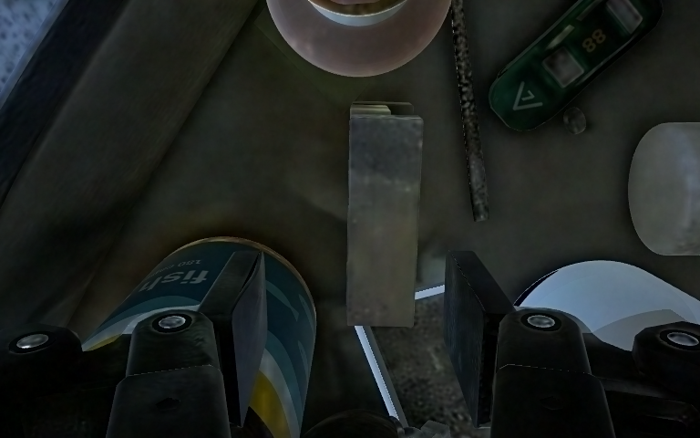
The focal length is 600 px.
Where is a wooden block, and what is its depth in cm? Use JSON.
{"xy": [379, 192], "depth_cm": 20.5}
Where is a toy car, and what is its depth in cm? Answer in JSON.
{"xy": [550, 69], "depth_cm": 23.4}
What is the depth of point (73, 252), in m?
0.232
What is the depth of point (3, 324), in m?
0.208
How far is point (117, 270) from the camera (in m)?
0.271
